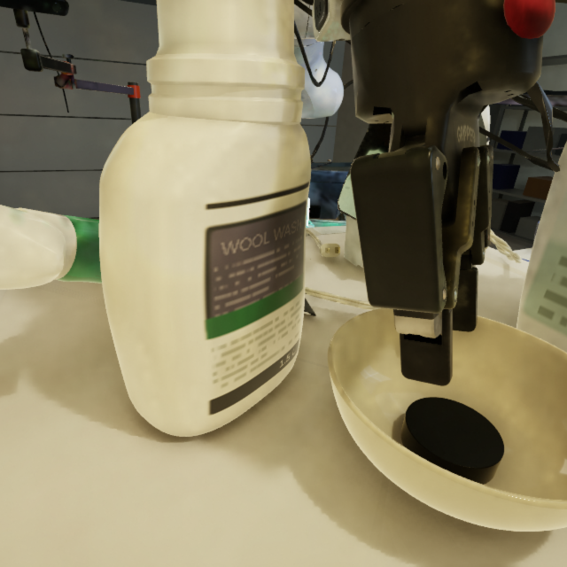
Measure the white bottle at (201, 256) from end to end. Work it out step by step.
Physical span ≈ 15.8 cm
Edges: (192, 435), (208, 119)
Span in the image = √((208 − 192)² + (435 − 119)²) = 316 px
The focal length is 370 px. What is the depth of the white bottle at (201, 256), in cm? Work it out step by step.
Depth = focal length × physical span / span in the image = 370 × 15.8 / 316 = 18.5 cm
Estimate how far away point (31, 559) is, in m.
0.150
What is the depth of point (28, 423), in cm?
21.3
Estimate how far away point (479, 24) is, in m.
0.126
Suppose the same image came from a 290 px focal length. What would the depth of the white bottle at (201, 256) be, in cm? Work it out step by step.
Depth = focal length × physical span / span in the image = 290 × 15.8 / 316 = 14.5 cm
